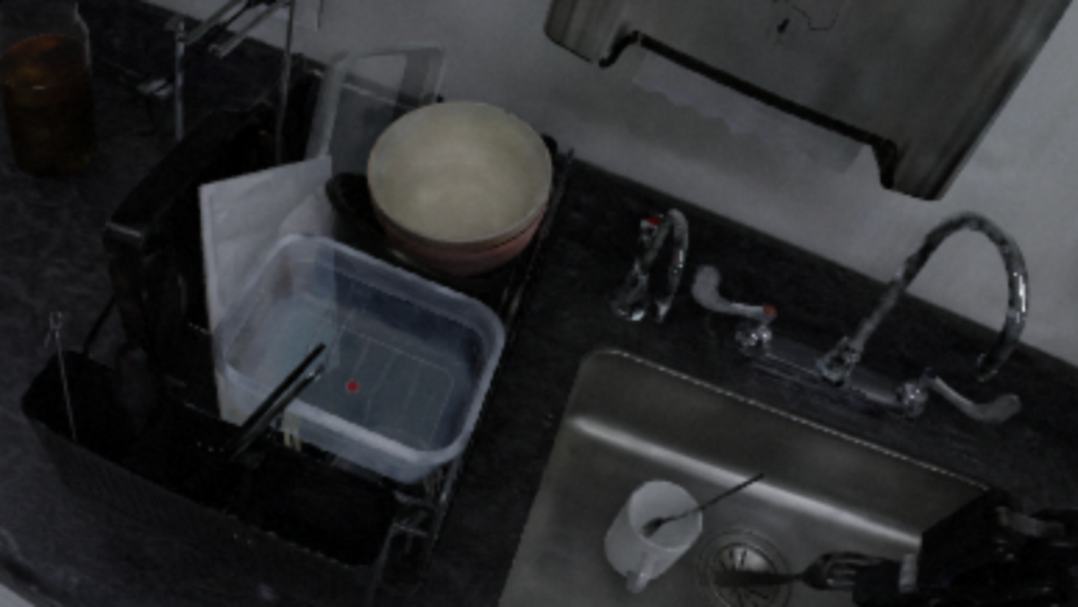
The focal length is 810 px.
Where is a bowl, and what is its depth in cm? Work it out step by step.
Position in the image: (500, 162)
Opposite edges: (368, 175), (551, 175)
Size in the image = 551 - 368 = 183 px
True size: about 15.2 cm
Distance = focal length * true size / size in the image = 810 * 15.2 / 183 = 67.3 cm
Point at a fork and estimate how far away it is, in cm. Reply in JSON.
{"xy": [825, 572], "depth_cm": 40.4}
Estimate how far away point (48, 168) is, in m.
0.745
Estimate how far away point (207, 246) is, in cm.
49.5
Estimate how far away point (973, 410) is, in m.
0.808
